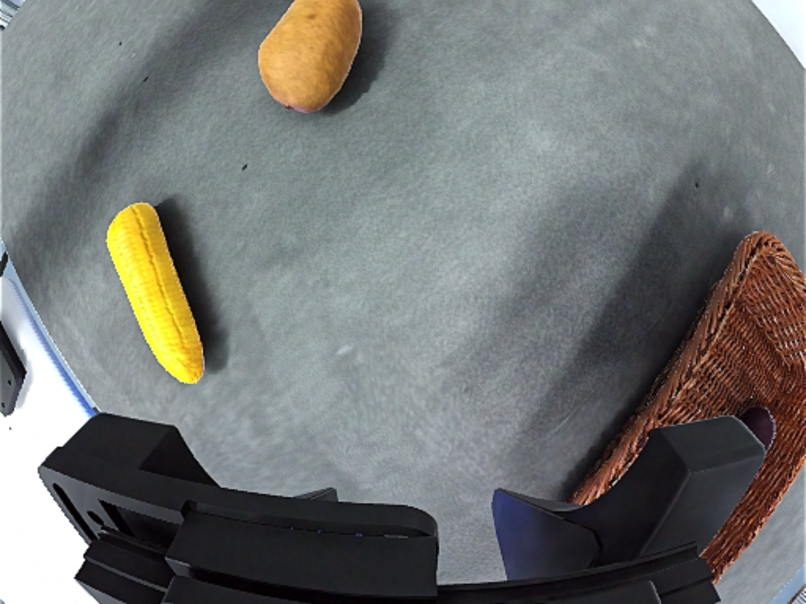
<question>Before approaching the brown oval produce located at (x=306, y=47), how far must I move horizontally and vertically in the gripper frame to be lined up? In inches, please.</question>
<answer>2.5in left, then 7.8in up</answer>
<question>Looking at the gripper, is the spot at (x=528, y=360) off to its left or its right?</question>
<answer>right</answer>
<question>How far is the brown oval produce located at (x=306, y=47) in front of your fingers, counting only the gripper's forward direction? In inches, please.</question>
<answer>roughly 4.6in</answer>
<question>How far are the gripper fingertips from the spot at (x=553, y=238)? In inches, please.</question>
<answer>roughly 7.1in</answer>
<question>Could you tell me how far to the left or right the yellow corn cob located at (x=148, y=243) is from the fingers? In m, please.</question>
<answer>0.176m left</answer>
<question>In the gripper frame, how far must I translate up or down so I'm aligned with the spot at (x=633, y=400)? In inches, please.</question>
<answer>1.1in down</answer>
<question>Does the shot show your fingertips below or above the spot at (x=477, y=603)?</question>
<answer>above</answer>
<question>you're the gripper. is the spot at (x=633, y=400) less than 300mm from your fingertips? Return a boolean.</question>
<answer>true</answer>
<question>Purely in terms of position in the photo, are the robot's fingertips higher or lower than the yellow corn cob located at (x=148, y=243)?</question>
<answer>lower</answer>
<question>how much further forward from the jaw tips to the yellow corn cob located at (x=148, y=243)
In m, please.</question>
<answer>roughly 0.104m</answer>
